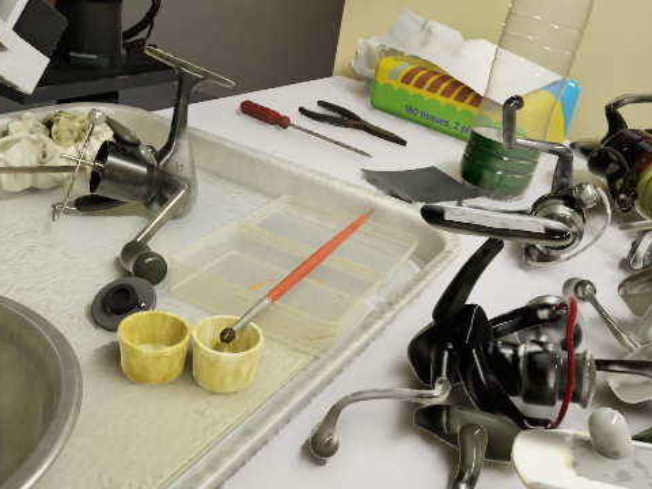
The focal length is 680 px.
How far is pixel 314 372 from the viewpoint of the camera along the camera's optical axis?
259 mm

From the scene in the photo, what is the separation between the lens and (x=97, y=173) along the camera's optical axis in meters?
0.412

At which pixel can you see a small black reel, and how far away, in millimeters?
[447,344], 294 millimeters

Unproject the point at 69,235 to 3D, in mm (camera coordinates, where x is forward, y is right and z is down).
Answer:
(383, -146, -5)

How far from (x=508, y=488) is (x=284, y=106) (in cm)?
53.2

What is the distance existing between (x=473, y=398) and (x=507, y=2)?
0.624 meters

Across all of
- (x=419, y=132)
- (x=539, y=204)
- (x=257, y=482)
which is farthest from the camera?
(x=419, y=132)

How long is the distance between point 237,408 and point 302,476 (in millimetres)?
41

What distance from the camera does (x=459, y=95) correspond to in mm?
692

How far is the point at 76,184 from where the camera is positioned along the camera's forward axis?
44.9cm

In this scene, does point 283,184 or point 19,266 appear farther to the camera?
point 283,184

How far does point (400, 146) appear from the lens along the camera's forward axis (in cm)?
66.1

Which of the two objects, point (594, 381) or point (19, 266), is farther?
point (19, 266)

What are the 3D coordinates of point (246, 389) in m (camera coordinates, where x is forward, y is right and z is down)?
(0.288, -0.034, 0.062)

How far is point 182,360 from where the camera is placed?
284 millimetres

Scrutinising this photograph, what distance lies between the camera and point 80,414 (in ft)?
0.844

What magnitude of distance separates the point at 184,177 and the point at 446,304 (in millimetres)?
196

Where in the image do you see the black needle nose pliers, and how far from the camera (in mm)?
(357, 121), 685 mm

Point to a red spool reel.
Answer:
(648, 181)

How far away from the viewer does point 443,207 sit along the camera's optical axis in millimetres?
291
